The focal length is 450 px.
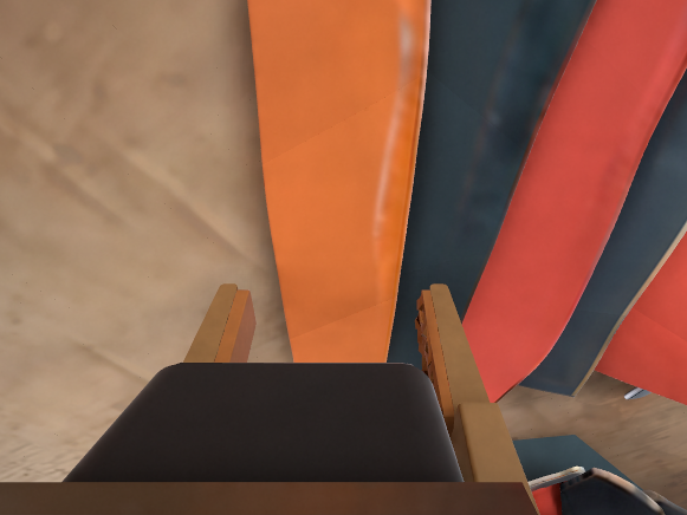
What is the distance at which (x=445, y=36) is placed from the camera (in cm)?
8.4

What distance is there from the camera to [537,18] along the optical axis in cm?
8.0

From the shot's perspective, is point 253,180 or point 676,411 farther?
point 676,411

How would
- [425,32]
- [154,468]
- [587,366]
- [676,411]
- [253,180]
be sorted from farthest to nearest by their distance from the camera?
[676,411] → [587,366] → [253,180] → [425,32] → [154,468]

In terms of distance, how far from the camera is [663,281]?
0.115 meters

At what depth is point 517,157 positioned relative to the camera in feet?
0.322

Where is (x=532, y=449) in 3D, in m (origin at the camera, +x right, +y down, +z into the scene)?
(0.079, 0.080, 0.186)

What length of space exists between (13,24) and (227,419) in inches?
3.79

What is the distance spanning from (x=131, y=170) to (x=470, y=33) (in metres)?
0.080

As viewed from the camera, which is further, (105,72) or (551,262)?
(551,262)

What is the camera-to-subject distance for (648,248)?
10.9cm

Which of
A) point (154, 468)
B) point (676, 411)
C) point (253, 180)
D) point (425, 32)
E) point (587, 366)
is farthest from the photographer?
point (676, 411)

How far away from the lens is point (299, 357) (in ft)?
0.466

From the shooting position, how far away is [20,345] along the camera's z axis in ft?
0.463

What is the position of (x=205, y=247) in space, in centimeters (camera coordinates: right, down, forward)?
(-3.7, -0.3, 12.0)

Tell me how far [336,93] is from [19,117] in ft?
0.224

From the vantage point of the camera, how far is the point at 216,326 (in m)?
0.099

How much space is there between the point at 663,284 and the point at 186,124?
125mm

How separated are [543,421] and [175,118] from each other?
0.566 feet

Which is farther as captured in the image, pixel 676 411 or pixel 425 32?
pixel 676 411

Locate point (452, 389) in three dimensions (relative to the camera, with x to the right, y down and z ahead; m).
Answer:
(0.021, 0.025, 0.085)

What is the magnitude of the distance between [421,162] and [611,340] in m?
0.082

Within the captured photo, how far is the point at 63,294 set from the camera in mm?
129
